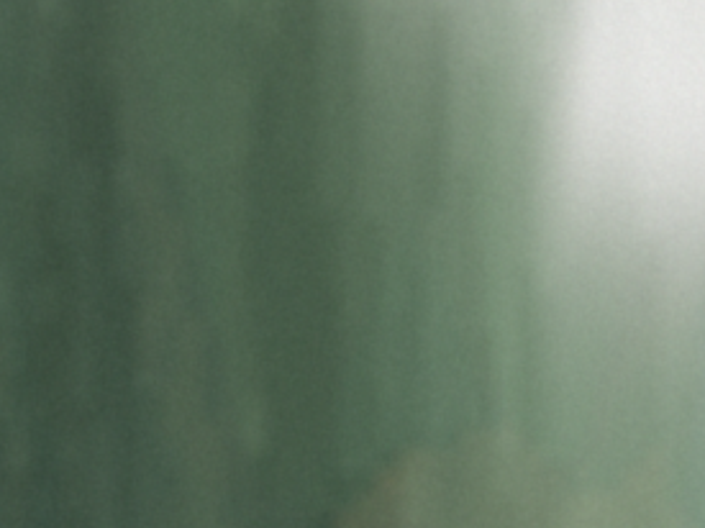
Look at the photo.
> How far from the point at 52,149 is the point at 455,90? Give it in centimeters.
3 cm.
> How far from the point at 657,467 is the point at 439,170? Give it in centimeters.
3 cm.
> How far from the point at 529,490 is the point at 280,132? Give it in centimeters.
4 cm.
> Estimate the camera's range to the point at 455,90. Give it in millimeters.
93 mm.
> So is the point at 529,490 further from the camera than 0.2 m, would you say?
No.
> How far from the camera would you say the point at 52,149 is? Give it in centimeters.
8 cm.
